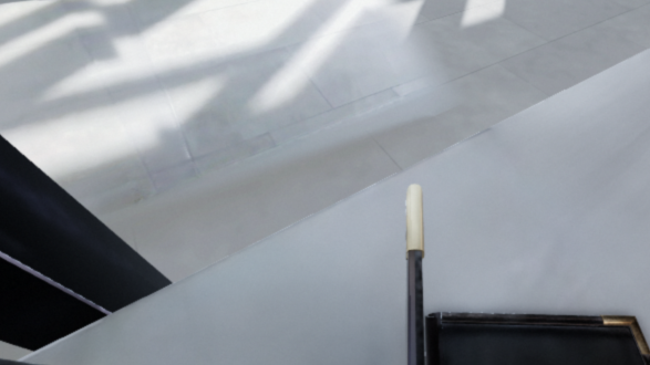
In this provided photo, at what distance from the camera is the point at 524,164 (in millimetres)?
305

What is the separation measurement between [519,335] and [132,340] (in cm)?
26.4

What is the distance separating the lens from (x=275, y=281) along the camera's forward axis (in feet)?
0.907

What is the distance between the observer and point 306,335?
245 millimetres

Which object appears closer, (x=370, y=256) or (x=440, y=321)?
(x=440, y=321)

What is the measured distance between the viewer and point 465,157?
0.324 metres

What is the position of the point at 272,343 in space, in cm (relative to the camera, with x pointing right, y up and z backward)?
(-2.8, -11.0, -24.7)

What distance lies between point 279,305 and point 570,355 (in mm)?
205

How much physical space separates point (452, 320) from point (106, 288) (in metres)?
0.277

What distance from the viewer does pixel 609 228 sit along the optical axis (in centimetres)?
24.4

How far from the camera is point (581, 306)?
0.212 meters

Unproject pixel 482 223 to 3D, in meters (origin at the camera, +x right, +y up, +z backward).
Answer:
(0.142, -0.037, -0.272)

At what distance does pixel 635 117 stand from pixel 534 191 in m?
0.191

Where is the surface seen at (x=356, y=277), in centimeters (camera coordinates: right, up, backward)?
(3.0, -7.4, -26.5)

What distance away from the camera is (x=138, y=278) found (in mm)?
393

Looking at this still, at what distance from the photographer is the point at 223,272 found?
0.952ft

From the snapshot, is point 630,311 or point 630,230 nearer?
point 630,311

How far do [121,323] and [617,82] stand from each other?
577mm

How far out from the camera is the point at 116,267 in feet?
1.184

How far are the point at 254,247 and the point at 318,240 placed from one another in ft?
0.169
